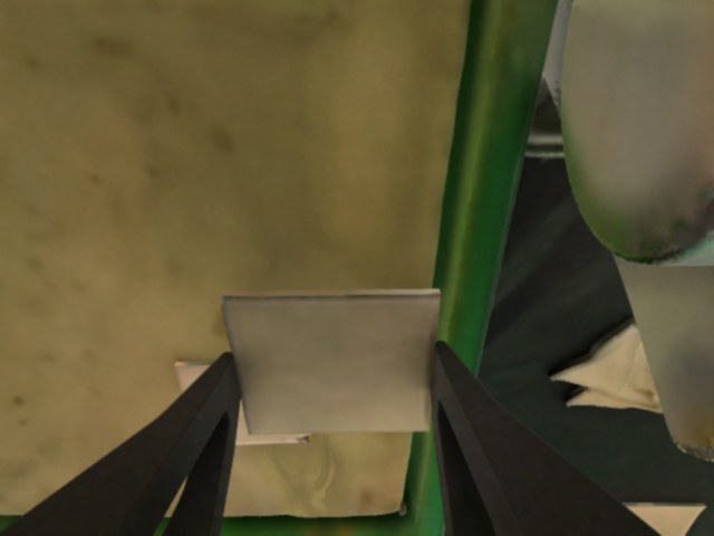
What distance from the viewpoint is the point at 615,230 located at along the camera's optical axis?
0.065m

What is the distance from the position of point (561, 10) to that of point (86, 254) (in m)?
0.157

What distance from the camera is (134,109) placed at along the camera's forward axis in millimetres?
150

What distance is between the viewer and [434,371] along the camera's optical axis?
13.6 cm

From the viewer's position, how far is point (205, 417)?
11.4 cm

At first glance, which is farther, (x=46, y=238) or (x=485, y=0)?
(x=46, y=238)

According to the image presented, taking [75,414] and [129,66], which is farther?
[75,414]

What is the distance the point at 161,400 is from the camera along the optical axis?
22.0 centimetres

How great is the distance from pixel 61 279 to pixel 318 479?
13.2 centimetres

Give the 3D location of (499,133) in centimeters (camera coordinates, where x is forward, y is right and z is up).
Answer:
(12.8, 3.3, 3.1)

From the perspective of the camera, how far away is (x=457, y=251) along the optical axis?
15.2 centimetres

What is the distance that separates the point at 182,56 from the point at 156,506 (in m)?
0.108

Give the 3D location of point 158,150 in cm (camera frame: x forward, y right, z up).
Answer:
(15.6, -5.7, 3.4)

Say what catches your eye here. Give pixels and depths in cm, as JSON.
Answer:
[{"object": "cream dough square", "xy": [375, 361], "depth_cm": 13.9}]

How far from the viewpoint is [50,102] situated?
0.148m

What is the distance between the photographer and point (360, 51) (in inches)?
5.35

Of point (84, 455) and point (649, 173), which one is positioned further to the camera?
point (84, 455)

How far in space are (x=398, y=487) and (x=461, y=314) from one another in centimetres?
10.6
